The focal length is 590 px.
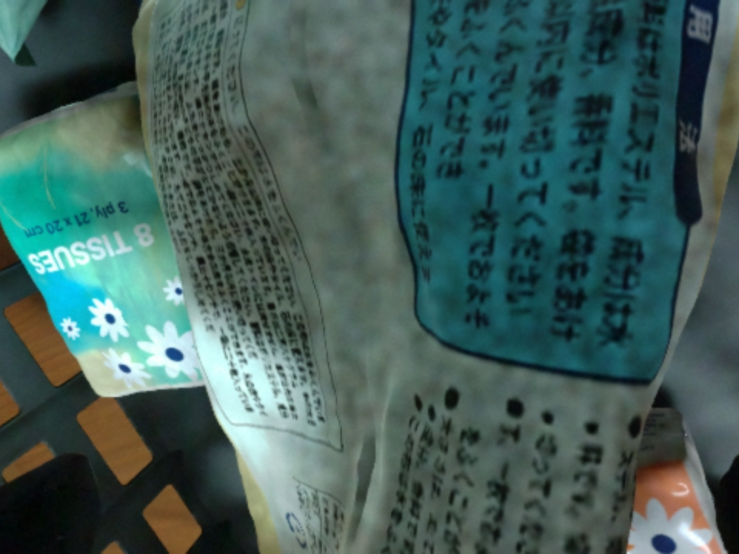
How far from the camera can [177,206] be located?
10.8cm

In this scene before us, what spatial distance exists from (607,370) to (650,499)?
8.4 cm

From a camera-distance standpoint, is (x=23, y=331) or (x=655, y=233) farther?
(x=23, y=331)

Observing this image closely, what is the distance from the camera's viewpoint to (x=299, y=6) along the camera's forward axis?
7.9 cm

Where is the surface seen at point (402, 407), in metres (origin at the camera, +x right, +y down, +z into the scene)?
(0.004, 0.016, 0.072)

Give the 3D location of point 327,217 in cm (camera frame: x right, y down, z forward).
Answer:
(-0.6, -0.9, 8.7)

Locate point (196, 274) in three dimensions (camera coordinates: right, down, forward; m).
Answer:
(-0.032, 0.000, 0.111)

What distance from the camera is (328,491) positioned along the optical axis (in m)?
0.106

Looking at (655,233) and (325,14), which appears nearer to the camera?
(655,233)

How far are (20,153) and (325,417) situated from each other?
0.329 ft

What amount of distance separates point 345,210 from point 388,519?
0.041 meters

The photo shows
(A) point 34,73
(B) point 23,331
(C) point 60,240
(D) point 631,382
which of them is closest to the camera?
(D) point 631,382

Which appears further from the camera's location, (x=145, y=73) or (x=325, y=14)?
(x=145, y=73)

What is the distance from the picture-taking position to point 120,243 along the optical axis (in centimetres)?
14.5

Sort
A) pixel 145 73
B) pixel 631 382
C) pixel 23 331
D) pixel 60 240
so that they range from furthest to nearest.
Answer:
pixel 23 331 > pixel 60 240 > pixel 145 73 > pixel 631 382

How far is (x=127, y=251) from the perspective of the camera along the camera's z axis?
145 mm

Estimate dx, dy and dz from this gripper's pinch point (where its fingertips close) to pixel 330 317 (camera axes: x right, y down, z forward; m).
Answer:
(-0.012, -0.028, 0.002)

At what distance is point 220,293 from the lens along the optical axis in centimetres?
11.0

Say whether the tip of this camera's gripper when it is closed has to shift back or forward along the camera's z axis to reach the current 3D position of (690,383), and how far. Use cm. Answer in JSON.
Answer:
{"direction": "forward", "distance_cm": 4.2}

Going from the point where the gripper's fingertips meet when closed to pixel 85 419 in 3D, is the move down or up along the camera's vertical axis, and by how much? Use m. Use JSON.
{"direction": "down", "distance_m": 0.033}

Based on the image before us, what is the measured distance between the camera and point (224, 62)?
0.090 meters

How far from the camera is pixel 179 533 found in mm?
293

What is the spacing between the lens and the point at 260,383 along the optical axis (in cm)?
11.3

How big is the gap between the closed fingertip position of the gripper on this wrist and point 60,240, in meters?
0.107

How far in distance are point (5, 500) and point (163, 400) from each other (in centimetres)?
12.2

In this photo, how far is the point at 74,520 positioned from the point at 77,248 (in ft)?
0.256

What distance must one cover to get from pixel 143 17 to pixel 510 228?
0.099 metres
